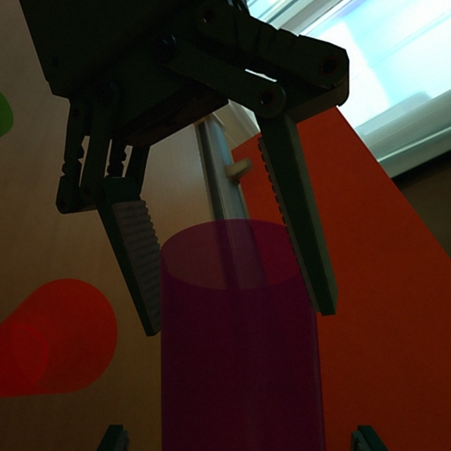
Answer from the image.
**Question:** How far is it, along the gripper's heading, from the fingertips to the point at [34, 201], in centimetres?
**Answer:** Around 21.6 cm to go.

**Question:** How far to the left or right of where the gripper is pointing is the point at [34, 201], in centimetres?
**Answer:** Estimate: 21.5 cm to the left.

